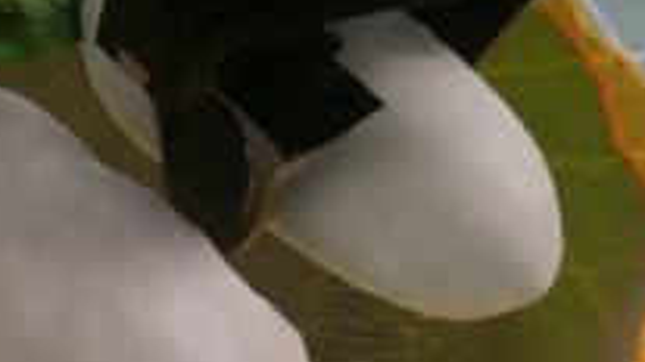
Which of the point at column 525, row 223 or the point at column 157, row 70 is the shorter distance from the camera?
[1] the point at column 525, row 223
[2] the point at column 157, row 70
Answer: [2] the point at column 157, row 70
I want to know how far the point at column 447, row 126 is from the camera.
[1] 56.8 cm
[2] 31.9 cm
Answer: [2] 31.9 cm
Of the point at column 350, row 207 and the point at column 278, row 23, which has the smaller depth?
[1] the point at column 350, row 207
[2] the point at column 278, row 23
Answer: [2] the point at column 278, row 23
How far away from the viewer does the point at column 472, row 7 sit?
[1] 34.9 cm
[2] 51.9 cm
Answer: [1] 34.9 cm
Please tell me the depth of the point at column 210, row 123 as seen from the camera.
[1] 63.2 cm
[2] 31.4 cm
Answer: [2] 31.4 cm
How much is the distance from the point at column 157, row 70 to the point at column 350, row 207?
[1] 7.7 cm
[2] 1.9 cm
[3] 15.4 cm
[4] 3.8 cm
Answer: [1] 7.7 cm
